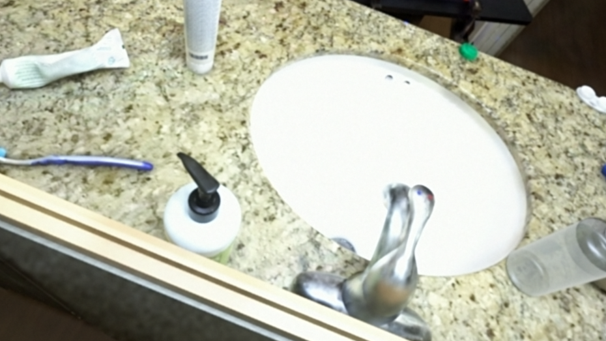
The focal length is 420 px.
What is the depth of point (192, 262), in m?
0.314
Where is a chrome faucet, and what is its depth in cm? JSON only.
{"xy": [399, 290], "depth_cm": 38.4}
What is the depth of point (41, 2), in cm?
60.2
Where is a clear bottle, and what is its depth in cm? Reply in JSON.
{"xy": [552, 268], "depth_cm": 45.6}
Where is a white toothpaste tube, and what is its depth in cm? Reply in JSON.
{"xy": [42, 66], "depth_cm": 51.7}
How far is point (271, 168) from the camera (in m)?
0.671
